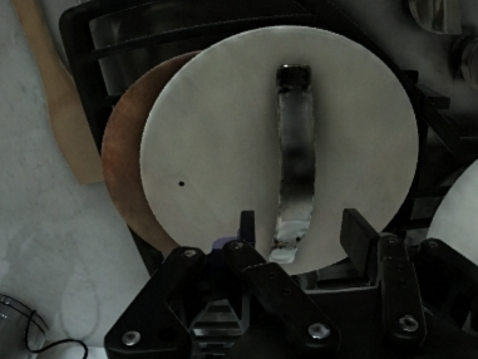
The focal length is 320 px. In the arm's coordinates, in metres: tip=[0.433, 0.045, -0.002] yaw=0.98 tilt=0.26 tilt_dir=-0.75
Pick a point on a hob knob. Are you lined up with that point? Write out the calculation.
Hob knob: at (472, 67)
Where the gripper would land: (295, 202)
Error right in the image ≈ 0.146 m
Error up in the image ≈ 0.084 m
Image right, in the arm's axes = (cos(yaw), sin(yaw)) = (cos(0.98), sin(0.98)) = (0.557, 0.830)
Image up, in the arm's axes = (-sin(yaw), cos(yaw)) = (-0.830, 0.557)
Move = error right × image right + error up × image up = 0.146 × (0.557, 0.830) + 0.084 × (-0.830, 0.557) = (0.012, 0.168) m
Target = tip + move = (0.433, 0.045) + (0.012, 0.168) = (0.445, 0.213) m
Length of the move = √(0.012² + 0.168²) = 0.168 m
Lined up (within 0.02 m)? 0.168 ≥ 0.02, so no
